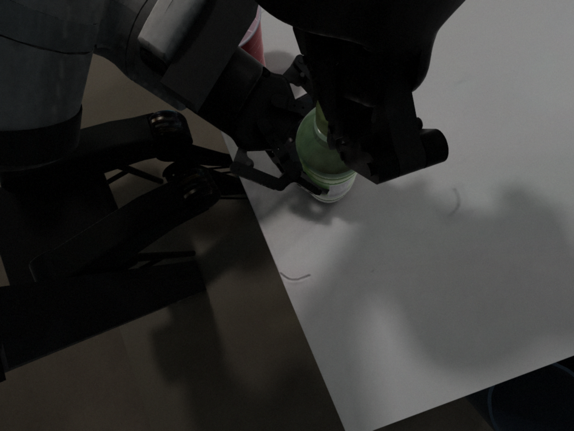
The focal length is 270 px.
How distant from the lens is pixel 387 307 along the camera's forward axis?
36.7 centimetres

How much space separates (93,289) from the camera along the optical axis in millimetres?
649

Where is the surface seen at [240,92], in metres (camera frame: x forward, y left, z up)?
(0.231, 0.041, 0.107)

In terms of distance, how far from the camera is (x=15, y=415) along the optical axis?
1.24 m

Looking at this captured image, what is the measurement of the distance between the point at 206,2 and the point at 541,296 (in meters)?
0.49

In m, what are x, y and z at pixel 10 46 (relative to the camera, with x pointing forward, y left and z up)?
(0.145, 0.151, 0.092)

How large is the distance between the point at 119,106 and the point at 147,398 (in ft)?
4.53

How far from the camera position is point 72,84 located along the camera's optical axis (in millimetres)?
184

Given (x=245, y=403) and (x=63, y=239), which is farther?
(x=245, y=403)

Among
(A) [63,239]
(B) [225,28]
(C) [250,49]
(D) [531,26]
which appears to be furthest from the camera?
(A) [63,239]

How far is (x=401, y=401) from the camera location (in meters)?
0.35

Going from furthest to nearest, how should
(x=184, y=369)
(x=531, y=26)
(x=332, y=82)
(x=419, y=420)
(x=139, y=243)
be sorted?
(x=184, y=369) → (x=419, y=420) → (x=139, y=243) → (x=531, y=26) → (x=332, y=82)

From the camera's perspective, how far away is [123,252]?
69.8 centimetres

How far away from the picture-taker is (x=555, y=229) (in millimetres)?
349

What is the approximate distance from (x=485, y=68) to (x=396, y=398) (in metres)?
0.48

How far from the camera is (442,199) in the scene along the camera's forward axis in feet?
1.22

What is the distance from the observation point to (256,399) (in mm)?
1106

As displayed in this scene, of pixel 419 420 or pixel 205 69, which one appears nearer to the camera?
pixel 205 69

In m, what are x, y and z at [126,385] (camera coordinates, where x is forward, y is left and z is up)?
(1.187, 0.716, -0.758)

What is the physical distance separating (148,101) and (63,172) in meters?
0.74

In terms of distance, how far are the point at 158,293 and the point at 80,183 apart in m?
0.41

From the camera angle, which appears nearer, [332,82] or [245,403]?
[332,82]

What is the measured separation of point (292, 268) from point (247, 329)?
2.863 feet
